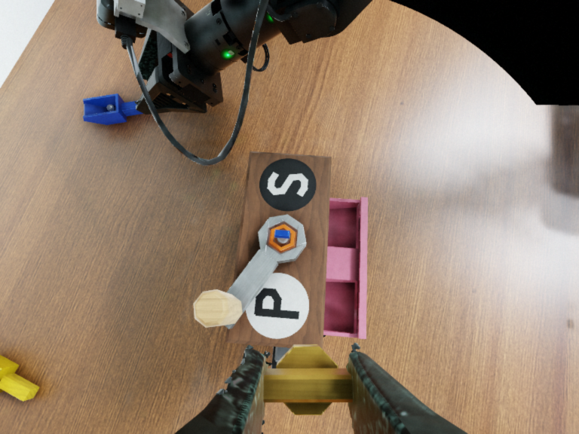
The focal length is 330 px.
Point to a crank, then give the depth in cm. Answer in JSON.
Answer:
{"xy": [231, 302], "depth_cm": 15.9}

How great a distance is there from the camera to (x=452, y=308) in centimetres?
35.9

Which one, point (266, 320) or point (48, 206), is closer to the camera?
point (266, 320)

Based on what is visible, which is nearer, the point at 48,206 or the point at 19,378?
the point at 19,378

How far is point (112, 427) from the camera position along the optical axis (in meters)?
0.329

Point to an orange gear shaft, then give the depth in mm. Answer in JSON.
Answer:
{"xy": [292, 234], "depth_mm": 199}

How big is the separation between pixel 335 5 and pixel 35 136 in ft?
1.337

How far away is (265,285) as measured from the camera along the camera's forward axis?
199 mm

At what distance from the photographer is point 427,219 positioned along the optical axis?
0.389 m

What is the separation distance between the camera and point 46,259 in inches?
14.92

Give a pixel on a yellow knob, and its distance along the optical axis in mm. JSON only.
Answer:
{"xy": [314, 376], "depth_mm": 93}

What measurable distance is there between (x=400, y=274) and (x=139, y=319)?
294mm

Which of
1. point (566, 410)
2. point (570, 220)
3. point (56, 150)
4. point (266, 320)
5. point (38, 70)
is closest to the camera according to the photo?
point (266, 320)

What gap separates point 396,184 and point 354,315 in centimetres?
19.6

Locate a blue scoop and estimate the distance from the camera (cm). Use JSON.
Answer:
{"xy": [96, 113], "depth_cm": 42.3}

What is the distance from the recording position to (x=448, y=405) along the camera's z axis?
13.06 inches

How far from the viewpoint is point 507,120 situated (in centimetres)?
42.6

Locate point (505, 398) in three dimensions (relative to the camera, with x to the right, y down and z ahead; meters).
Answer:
(0.219, 0.184, 0.333)

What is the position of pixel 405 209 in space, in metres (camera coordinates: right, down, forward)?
(0.138, -0.009, 0.392)

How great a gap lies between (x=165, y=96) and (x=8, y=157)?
0.752 feet

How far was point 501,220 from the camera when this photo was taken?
0.387m

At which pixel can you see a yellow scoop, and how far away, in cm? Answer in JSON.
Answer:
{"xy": [18, 386], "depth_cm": 32.7}
